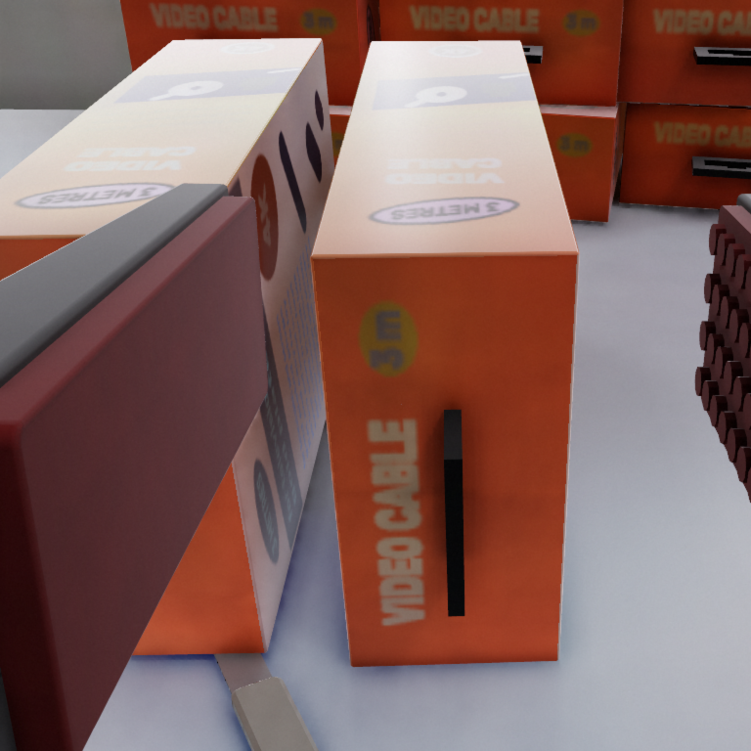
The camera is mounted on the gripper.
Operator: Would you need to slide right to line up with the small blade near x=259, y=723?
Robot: no
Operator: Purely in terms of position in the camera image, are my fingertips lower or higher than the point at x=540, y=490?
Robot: higher
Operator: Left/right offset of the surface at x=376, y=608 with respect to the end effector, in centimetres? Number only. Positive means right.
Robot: -2.3
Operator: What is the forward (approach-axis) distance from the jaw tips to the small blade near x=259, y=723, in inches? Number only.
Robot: 2.4
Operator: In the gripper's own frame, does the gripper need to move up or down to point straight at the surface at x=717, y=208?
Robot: down
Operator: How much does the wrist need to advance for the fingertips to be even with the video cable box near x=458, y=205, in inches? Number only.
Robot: 3.4
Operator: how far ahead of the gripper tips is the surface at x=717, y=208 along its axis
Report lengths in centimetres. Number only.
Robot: 34.3
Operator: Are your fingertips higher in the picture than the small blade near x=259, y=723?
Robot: yes
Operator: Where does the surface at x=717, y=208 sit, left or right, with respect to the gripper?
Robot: right
